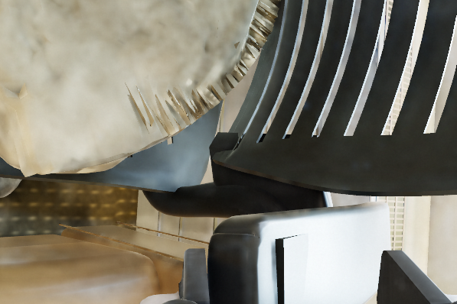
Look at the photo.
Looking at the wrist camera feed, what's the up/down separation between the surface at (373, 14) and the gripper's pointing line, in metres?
up 0.092 m

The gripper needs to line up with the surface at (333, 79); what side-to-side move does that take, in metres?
right 0.067 m

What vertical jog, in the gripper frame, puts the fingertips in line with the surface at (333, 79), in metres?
up 0.046 m

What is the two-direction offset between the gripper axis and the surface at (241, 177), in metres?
right 0.002 m / down 0.029 m

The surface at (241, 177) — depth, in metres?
0.393 m

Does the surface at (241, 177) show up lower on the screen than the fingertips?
no

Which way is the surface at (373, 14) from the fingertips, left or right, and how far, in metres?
right 0.097 m

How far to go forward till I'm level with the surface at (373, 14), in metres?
0.232 m

